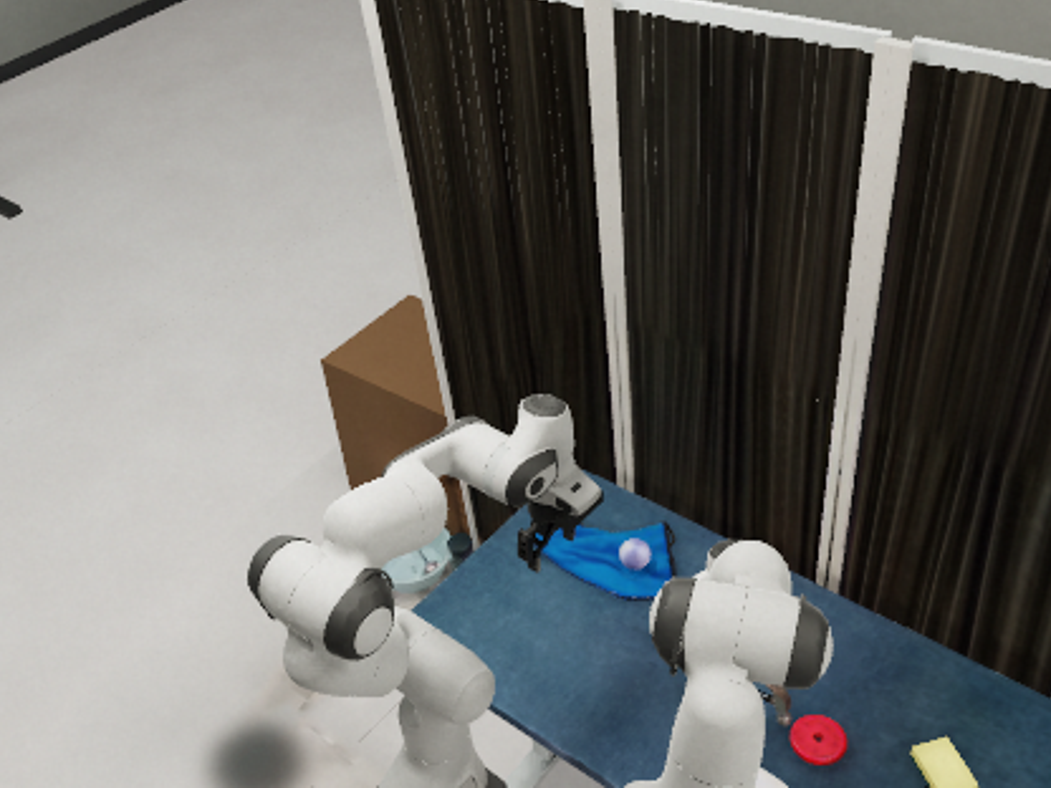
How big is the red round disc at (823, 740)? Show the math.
Physical size ~ 9.3 cm
Opposite edges: (791, 740), (846, 740)
Apparent size = 846 - 791 = 55 px
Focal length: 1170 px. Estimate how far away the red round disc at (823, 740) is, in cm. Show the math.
Distance from the camera = focal length * physical size / apparent size = 1170 * 9.3 / 55 = 197.8 cm
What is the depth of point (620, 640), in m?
2.244
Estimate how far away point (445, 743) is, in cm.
186.1
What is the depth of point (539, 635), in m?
2.270
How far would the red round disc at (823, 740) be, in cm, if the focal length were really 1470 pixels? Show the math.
Distance from the camera = focal length * physical size / apparent size = 1470 * 9.3 / 55 = 248.6 cm
